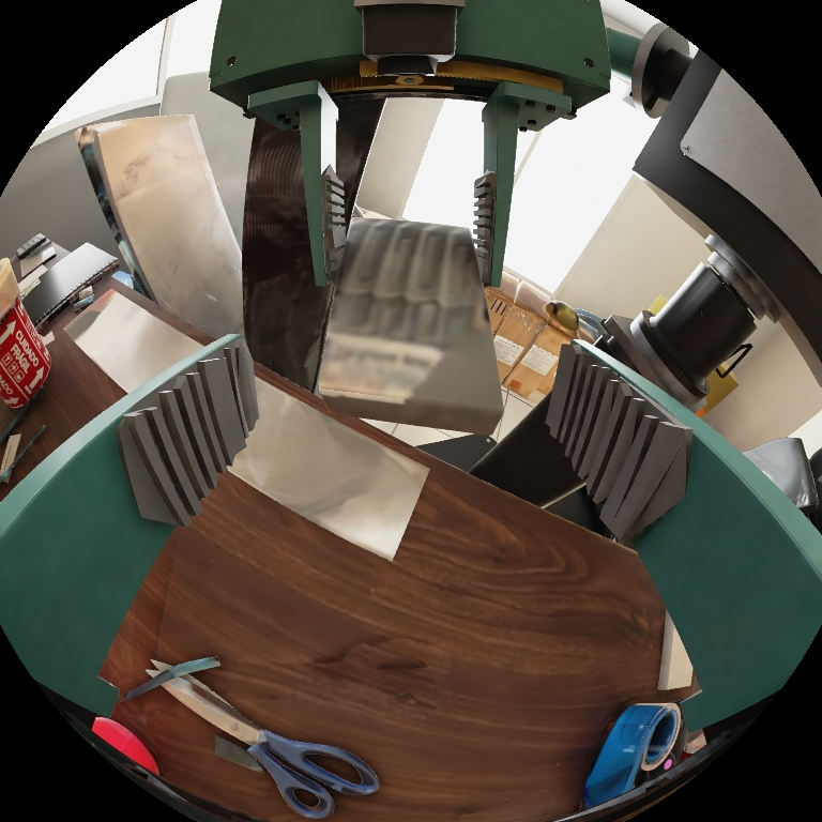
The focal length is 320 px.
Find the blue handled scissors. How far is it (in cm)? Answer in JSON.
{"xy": [222, 719], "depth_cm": 12.5}
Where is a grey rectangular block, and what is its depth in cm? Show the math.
Location: (427, 317)
Edge pixels: (330, 311), (492, 333)
Size in the image = √((492 - 330)² + (333 - 311)²) = 163 px
Actual size ≈ 5.7 cm
Depth = focal length × actual size / size in the image = 320 × 5.7 / 163 = 11.2 cm
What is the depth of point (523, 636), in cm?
23.8
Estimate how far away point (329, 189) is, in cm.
9.4
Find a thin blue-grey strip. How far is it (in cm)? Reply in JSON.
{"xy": [199, 665], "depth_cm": 14.5}
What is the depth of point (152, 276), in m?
0.439
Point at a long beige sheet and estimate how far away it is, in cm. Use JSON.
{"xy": [373, 514], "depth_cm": 26.9}
